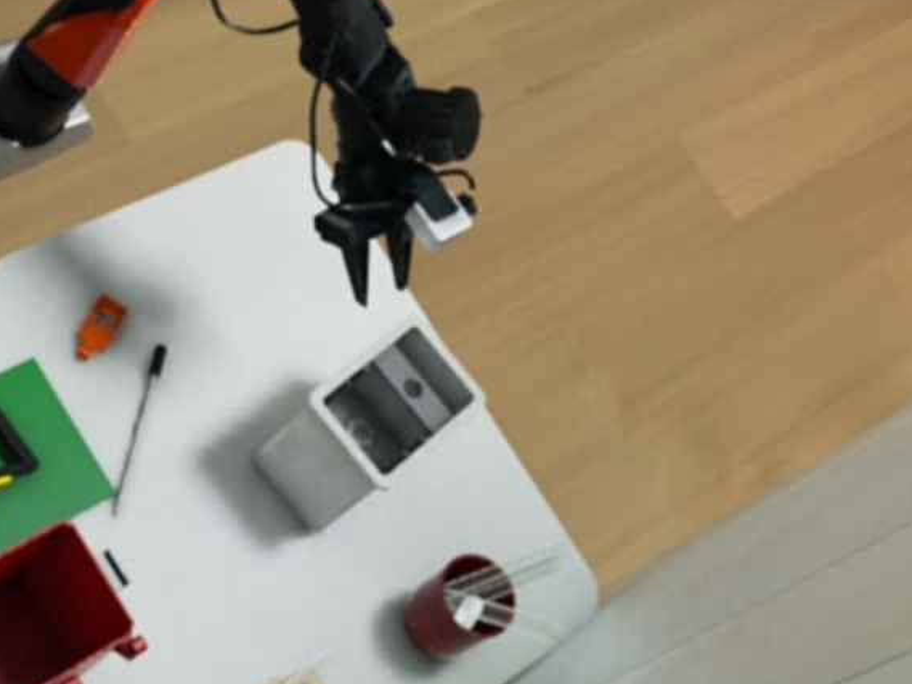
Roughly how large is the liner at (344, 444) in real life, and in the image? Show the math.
True span ≈ 21.0 cm
Edges: (282, 496), (452, 356)
Span in the image = sqrt((452 - 282)^2 + (496 - 356)^2) = 220 px
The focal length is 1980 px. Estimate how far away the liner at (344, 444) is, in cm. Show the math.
Distance = focal length * true span / span in the image = 1980 * 21.0 / 220 = 189.0 cm
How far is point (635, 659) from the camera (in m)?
1.483
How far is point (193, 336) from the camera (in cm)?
192.9
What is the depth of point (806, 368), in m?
3.391
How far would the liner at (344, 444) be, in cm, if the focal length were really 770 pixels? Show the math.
Distance = focal length * true span / span in the image = 770 * 21.0 / 220 = 73.5 cm
